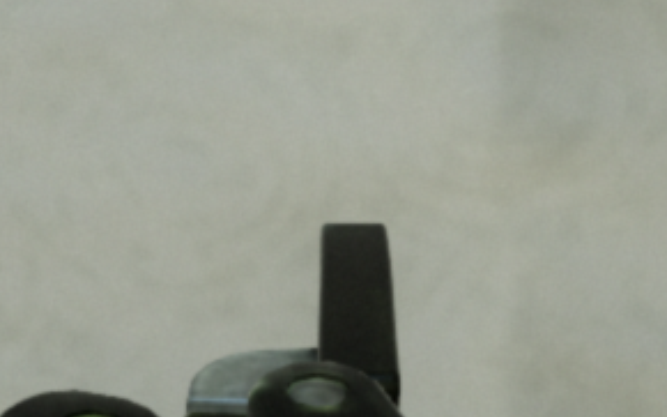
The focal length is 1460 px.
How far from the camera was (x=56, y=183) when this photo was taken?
0.665 ft

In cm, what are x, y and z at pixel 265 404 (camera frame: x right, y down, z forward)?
(-0.5, 1.6, 11.8)

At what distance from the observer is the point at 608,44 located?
0.197 metres

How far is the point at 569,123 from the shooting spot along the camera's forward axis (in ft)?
0.657

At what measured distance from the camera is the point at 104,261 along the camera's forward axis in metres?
0.208

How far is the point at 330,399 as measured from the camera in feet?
0.390

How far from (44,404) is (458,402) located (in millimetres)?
109

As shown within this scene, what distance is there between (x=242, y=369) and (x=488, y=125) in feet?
0.251

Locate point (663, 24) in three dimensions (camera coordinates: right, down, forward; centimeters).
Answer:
(4.4, -2.5, 19.6)

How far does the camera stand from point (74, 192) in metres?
0.203

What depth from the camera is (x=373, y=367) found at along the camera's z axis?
0.428 feet

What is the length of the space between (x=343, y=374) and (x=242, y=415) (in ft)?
0.036

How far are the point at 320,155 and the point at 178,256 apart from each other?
0.084 ft

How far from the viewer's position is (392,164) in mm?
202

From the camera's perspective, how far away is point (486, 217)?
0.677 ft

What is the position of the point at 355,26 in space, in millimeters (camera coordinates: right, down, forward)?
(3, -24, 195)

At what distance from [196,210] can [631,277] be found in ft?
0.206
